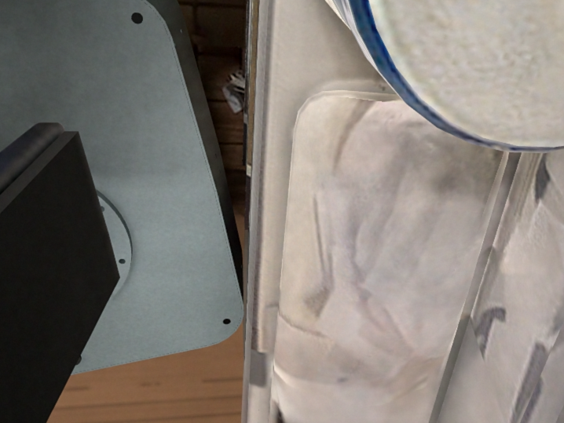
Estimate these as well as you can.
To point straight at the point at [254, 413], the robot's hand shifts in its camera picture down.
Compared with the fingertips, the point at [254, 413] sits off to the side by 2.1 inches to the left.
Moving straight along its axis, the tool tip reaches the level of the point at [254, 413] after 5.0 inches.
